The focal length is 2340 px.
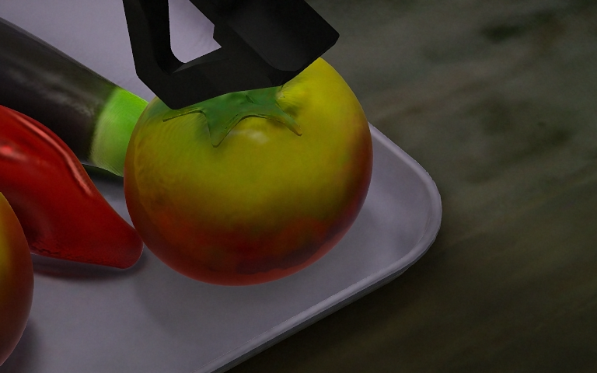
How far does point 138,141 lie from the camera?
0.660 m

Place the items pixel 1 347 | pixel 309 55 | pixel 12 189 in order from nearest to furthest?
pixel 309 55 → pixel 1 347 → pixel 12 189

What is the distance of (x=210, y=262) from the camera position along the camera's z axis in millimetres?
657

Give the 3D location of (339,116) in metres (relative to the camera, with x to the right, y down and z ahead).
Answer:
(0.012, -0.020, 0.659)

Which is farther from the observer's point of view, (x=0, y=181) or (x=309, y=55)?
(x=0, y=181)

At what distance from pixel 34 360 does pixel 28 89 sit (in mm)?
91

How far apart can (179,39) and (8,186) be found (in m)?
0.109

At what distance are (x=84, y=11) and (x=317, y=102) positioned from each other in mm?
147

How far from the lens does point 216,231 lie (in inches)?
25.57

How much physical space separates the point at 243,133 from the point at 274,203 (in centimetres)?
2.1

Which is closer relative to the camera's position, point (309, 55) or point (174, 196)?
point (309, 55)

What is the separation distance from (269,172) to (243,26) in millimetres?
119

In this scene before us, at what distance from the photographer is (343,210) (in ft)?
2.180

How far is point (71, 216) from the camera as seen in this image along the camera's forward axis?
0.680 m

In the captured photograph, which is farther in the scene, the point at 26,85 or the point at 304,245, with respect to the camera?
the point at 26,85

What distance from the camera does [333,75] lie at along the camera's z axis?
2.203 feet

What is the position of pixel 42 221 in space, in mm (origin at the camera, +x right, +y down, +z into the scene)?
(-74, 10, 679)

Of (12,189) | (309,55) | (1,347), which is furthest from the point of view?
(12,189)

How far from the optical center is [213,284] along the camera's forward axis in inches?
26.88

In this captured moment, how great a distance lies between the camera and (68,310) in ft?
2.220

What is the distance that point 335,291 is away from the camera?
680 millimetres

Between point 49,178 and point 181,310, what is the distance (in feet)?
0.179

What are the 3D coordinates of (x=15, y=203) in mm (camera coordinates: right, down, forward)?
(-82, 5, 678)
